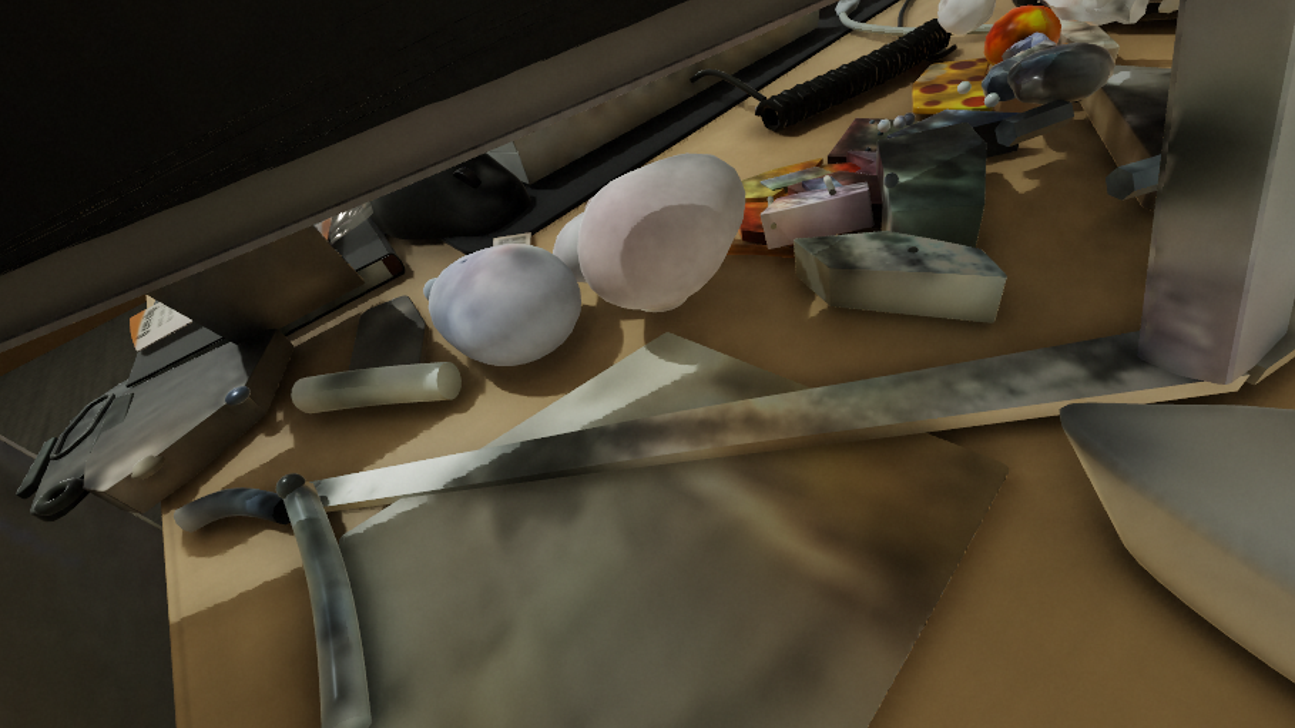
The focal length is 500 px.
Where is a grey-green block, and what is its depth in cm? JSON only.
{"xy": [829, 269], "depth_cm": 18.3}
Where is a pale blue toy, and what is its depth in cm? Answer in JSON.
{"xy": [523, 321], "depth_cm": 18.9}
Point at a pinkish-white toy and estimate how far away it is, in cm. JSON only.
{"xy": [633, 222], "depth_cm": 17.4}
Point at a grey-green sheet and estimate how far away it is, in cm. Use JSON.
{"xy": [671, 674], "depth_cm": 11.5}
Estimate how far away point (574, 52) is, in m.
0.15
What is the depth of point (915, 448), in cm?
14.1
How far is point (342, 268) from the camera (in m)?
0.27
